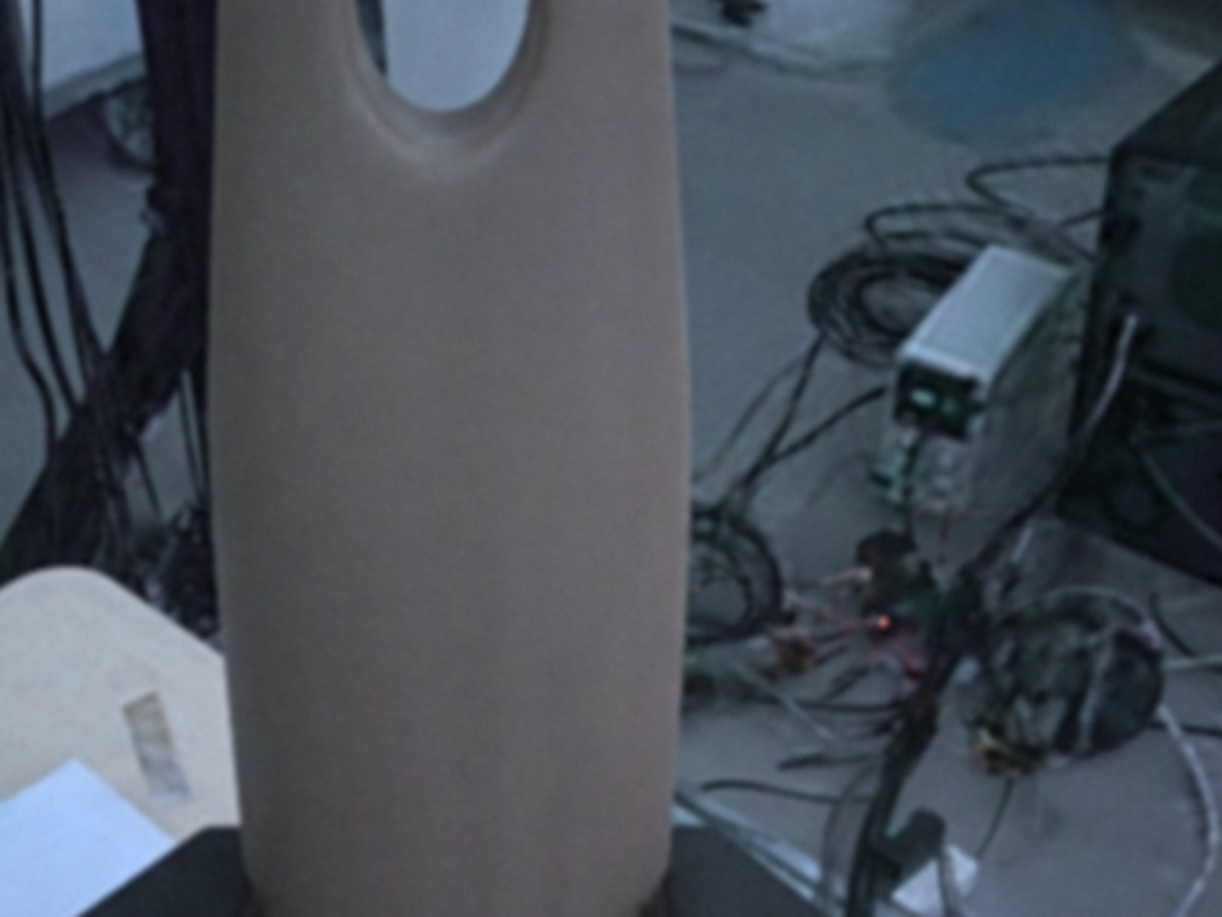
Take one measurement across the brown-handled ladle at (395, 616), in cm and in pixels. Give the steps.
Physical size: about 2.3 cm
Endpoints: (221, 616), (684, 616)
Size in the image = 684 - 221 = 463 px
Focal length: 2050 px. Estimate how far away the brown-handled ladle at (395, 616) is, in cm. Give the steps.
Distance from the camera = focal length * physical size / size in the image = 2050 * 2.3 / 463 = 10.2 cm
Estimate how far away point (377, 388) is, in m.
0.09
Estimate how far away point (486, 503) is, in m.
0.10
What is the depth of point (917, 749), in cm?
149.6
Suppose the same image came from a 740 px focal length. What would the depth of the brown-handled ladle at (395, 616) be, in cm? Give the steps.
Distance from the camera = focal length * physical size / size in the image = 740 * 2.3 / 463 = 3.7 cm
